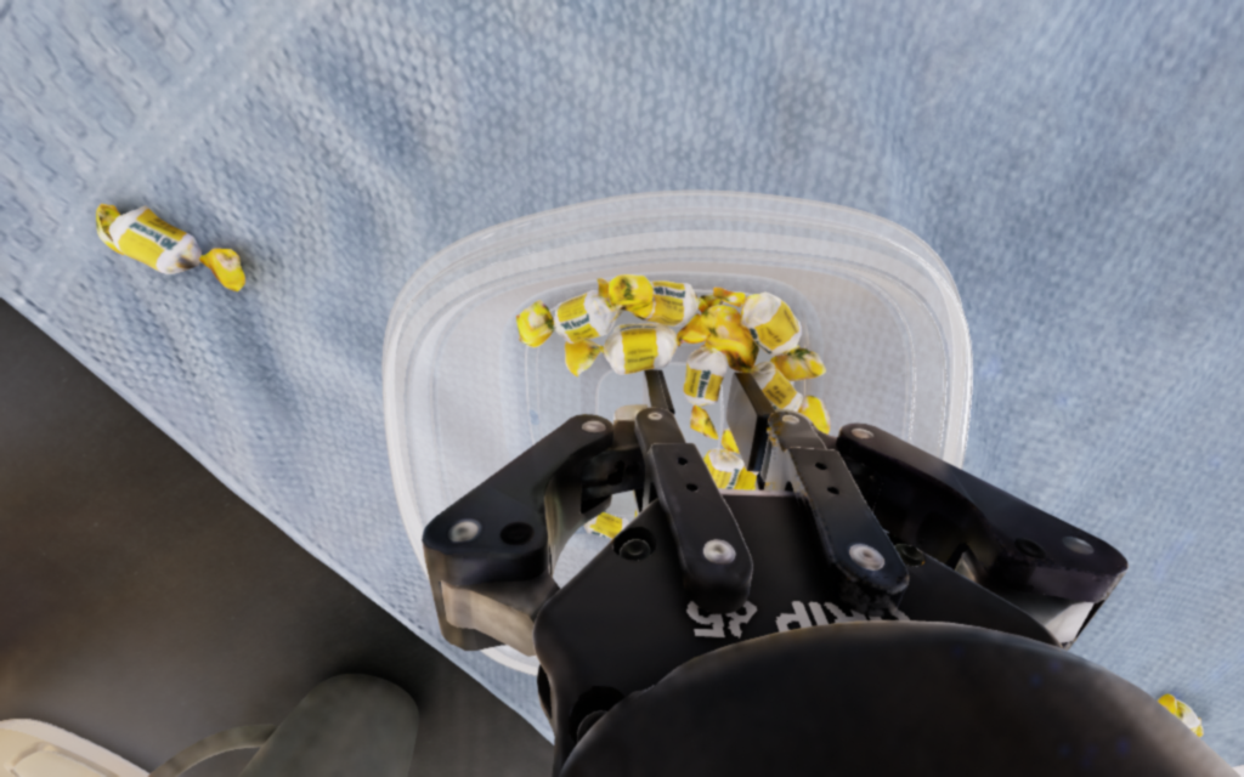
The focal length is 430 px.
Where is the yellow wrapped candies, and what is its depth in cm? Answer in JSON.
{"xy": [789, 358], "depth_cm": 16.9}
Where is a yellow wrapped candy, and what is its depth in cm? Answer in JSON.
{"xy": [701, 384], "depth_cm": 16.7}
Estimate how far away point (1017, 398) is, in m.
0.18
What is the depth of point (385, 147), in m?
0.14
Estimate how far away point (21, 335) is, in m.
0.18
